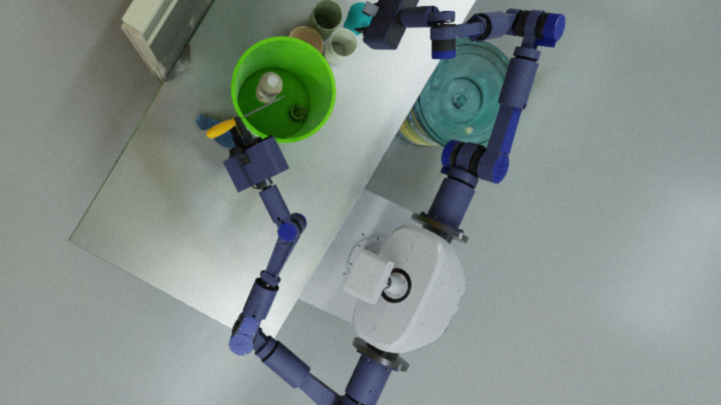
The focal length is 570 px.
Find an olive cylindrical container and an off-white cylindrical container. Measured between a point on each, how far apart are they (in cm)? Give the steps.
Olive cylindrical container: pixel (326, 10), depth ≈ 182.9 cm
Off-white cylindrical container: pixel (345, 44), depth ≈ 188.4 cm
Offset across the image ≈ 11.1 cm
Depth offset = 188.4 − 182.9 = 5.5 cm
Total distance = √(offset across the image² + depth offset²) = √(11.1² + 5.5²) = 12.4 cm
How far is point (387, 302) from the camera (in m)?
1.494
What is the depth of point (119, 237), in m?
1.825
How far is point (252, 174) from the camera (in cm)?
134.9
